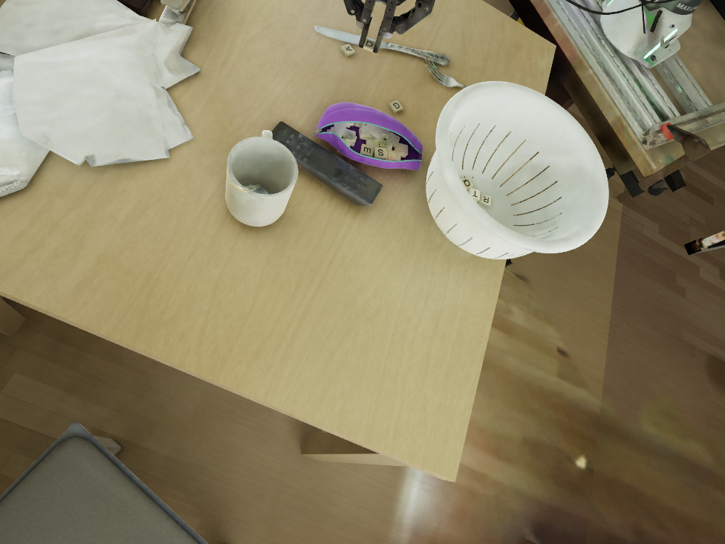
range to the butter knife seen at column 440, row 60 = 856 millimetres
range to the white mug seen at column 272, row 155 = 595 millimetres
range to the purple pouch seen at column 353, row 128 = 744 millimetres
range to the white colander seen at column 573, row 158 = 685 millimetres
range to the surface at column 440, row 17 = 908 millimetres
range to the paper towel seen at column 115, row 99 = 600 millimetres
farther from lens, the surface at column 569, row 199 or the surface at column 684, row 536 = the surface at column 684, row 536
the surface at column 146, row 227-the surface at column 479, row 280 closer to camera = the surface at column 146, row 227
